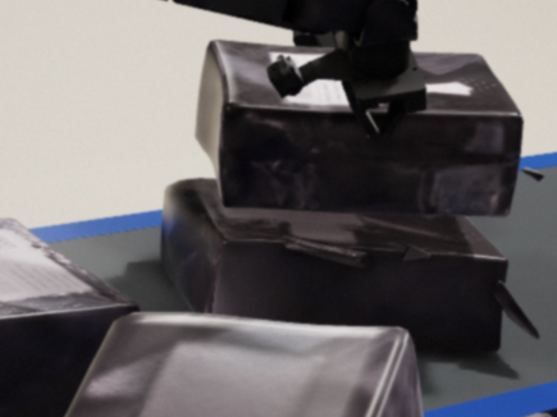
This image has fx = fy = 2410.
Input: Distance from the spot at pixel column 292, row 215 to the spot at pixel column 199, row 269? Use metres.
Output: About 0.11 m
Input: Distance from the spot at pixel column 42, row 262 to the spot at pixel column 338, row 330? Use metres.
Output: About 0.67 m
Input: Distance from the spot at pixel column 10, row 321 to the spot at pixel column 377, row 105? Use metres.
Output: About 0.40 m
